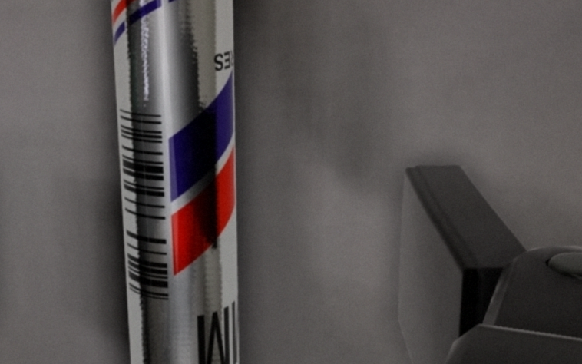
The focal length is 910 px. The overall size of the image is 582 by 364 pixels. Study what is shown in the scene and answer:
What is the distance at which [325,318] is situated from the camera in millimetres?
137

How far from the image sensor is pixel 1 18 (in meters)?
0.12

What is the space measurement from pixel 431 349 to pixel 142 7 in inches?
2.02

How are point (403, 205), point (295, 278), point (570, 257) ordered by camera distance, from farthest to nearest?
point (295, 278), point (403, 205), point (570, 257)

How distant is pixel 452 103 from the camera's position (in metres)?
0.13

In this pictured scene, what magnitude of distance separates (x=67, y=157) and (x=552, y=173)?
0.226 feet

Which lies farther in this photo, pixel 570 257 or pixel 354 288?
pixel 354 288

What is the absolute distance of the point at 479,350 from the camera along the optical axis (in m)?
0.05

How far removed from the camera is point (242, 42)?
0.12 m

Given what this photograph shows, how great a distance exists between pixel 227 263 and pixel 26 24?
42 millimetres

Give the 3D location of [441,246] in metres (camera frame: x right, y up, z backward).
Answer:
(0.015, -0.006, -0.090)

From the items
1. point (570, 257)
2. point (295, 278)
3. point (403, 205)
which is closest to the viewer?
point (570, 257)

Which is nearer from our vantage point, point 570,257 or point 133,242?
point 570,257

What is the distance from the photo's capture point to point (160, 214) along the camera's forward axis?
115 millimetres

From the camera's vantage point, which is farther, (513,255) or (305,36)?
(305,36)

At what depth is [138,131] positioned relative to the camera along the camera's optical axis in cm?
11.3

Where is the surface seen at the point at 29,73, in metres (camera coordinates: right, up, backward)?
(-0.036, 0.015, -0.125)

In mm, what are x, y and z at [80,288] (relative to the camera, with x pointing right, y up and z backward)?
(-31, -16, -134)

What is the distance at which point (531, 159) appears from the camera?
13.1 centimetres

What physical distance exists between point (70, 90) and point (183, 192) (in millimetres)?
25

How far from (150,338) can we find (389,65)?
49 millimetres

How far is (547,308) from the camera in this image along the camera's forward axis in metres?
0.06
